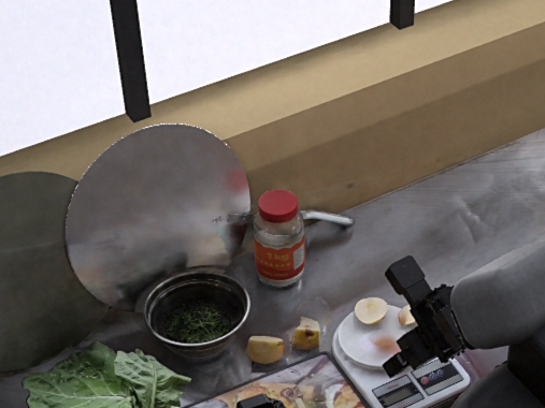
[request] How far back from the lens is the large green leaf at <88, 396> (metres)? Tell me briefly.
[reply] Roughly 1.94 metres from the viewpoint.
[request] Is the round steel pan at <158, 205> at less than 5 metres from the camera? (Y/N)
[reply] Y.
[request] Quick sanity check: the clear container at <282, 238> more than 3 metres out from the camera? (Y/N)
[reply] N.
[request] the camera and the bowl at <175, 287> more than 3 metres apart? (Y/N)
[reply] N.
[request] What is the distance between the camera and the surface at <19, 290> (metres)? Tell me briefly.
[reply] About 2.05 metres.
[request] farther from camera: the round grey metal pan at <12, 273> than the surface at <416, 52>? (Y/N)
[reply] N.
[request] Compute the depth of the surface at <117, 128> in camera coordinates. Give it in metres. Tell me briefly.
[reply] 2.20 metres from the camera.
